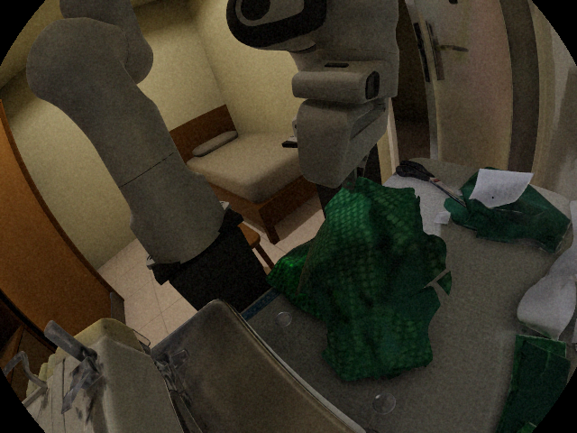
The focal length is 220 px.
Seen from the camera, the grey metal lever at [92, 367] lies at a depth of 6 cm.
The depth of the white scrap material at [525, 302] is 15 cm.
Of the point at [379, 302] and the dark green fabric at [451, 206], the camera is closer to the point at [379, 302].
The black handled scissors at [432, 179] and the white paper slip at [500, 194] differ in depth, and the closer of them is the white paper slip.
Out of the green patterned fabric at [360, 301] and the point at [146, 185], the one further from the camera is the point at [146, 185].
The depth of the point at [501, 159] is 77 cm.
From where the picture was taken, the point at [369, 226] is about 24 cm away.
